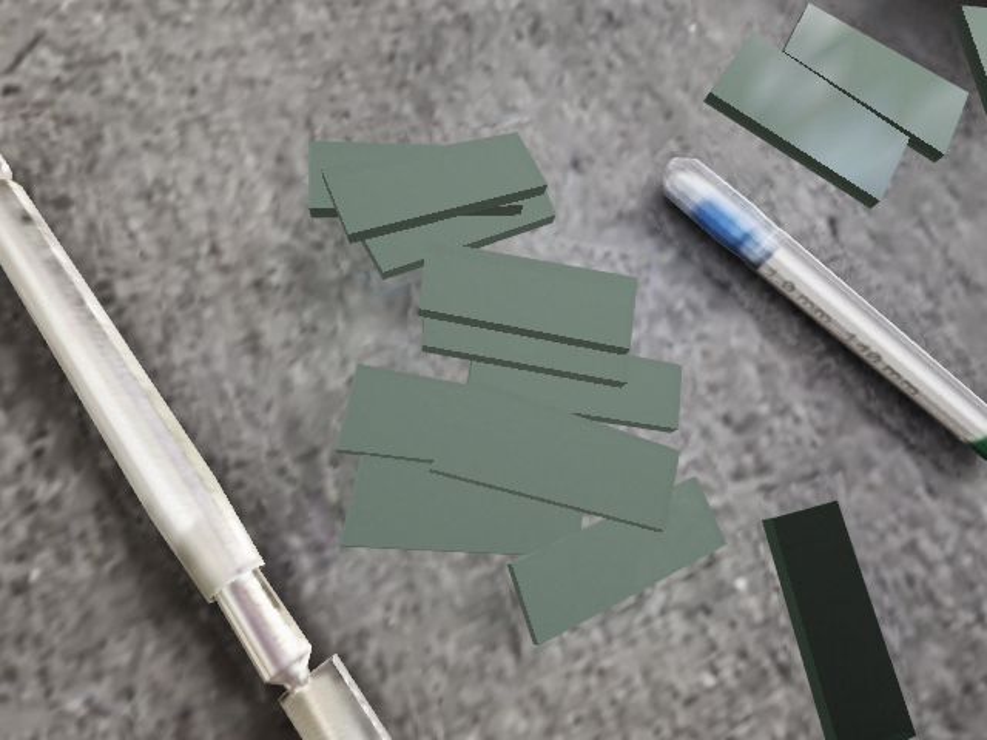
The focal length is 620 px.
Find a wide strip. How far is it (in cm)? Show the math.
Position in the image: (867, 161)
Edge pixels: (727, 66), (891, 175)
Span in the image = sqrt((891 - 727)^2 + (175 - 66)^2) = 197 px
Real span ≈ 7.4 cm
Distance from the camera = focal length * real span / span in the image = 620 * 7.4 / 197 = 23.3 cm
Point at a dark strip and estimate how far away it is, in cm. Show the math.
Position in the image: (859, 685)
Edge pixels: (797, 642), (875, 616)
Span in the image = sqrt((875 - 797)^2 + (642 - 616)^2) = 82 px
Real span ≈ 2.4 cm
Distance from the camera = focal length * real span / span in the image = 620 * 2.4 / 82 = 18.1 cm
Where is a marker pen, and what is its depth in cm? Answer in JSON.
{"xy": [774, 265], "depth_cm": 20.0}
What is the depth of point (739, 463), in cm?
18.8
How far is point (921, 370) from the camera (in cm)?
19.3
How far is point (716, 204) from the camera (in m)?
0.201
